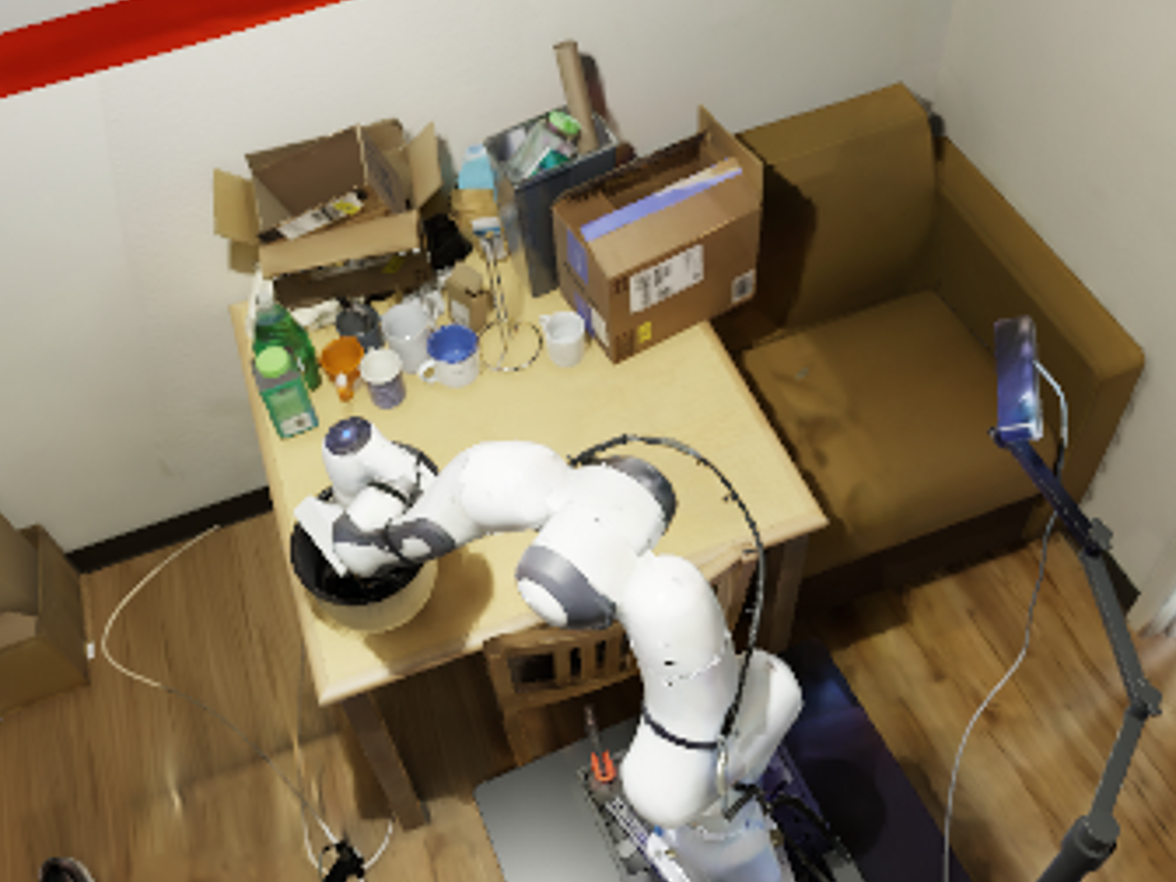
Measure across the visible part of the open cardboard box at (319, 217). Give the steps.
Real size ~ 39.1 cm
Edges: (222, 237), (433, 195)
Size in pixels = sqrt((433 - 222)**2 + (237 - 195)**2) = 215 px
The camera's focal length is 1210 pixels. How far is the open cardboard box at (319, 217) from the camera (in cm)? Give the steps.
Distance = focal length * real size / size in pixels = 1210 * 39.1 / 215 = 220.1 cm
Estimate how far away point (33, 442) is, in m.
2.686
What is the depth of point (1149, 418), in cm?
237.8
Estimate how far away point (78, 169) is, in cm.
221.0
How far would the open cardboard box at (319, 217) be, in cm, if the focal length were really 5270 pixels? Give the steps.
Distance = focal length * real size / size in pixels = 5270 * 39.1 / 215 = 958.4 cm
